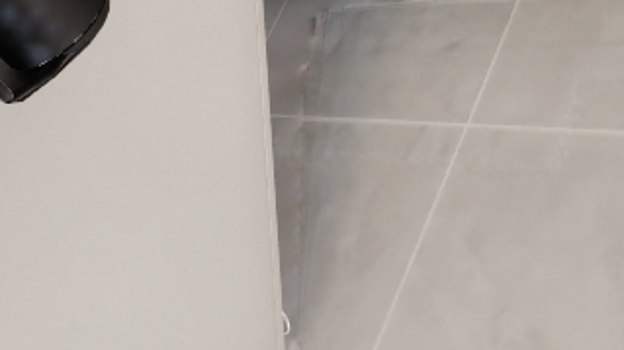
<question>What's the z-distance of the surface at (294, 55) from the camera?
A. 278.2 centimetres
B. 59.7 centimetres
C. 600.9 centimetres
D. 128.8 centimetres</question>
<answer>D.</answer>
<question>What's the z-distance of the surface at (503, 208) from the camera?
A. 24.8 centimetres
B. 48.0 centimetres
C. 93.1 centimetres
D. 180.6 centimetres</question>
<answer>C.</answer>
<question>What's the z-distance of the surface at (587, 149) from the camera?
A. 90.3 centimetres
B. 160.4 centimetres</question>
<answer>A.</answer>
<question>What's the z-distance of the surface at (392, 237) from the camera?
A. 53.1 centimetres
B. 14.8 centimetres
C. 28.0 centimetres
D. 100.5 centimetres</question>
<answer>D.</answer>
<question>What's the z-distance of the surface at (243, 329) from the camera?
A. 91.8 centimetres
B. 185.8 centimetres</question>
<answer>A.</answer>
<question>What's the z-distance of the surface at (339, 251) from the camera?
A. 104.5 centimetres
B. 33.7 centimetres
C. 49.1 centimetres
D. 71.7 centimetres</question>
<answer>A.</answer>
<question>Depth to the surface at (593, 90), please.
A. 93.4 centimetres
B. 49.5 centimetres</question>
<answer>A.</answer>
